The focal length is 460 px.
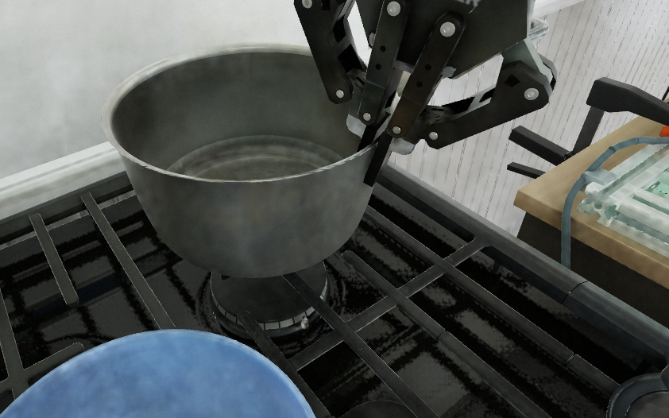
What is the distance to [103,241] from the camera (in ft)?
1.479

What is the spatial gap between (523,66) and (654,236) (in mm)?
414

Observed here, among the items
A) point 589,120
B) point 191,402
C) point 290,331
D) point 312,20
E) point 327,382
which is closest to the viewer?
point 312,20

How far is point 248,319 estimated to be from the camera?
33.1 cm

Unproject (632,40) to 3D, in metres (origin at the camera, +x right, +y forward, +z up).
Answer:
(0.786, 1.369, 0.448)

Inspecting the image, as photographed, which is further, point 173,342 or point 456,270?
point 456,270

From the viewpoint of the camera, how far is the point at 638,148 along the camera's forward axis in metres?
0.683

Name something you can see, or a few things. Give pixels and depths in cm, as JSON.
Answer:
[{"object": "grey pot", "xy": [261, 177], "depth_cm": 39.1}]

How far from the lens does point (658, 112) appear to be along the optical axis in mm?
626

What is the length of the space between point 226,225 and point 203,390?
0.318ft

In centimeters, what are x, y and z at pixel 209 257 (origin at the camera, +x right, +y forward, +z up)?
(-8.0, 28.2, -3.1)

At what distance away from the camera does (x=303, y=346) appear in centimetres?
38.3

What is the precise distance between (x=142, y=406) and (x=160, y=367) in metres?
0.027

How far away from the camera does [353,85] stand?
0.251 metres

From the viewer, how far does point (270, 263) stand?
0.937 ft

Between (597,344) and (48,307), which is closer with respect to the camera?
(597,344)

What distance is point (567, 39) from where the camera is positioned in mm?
1145

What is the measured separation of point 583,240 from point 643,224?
0.058m
